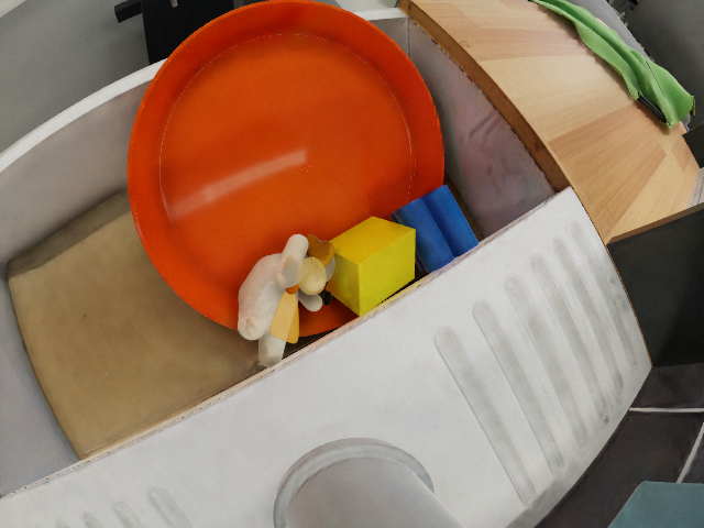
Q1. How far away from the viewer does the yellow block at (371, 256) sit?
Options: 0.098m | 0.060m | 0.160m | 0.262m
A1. 0.160m

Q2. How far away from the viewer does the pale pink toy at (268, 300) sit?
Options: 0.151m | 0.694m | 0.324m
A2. 0.151m

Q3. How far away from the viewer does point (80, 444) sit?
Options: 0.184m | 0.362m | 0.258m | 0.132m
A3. 0.132m

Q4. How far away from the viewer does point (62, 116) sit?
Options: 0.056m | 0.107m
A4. 0.107m

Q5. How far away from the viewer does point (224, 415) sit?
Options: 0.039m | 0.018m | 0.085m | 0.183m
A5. 0.085m

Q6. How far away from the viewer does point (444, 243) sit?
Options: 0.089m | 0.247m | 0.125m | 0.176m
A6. 0.176m

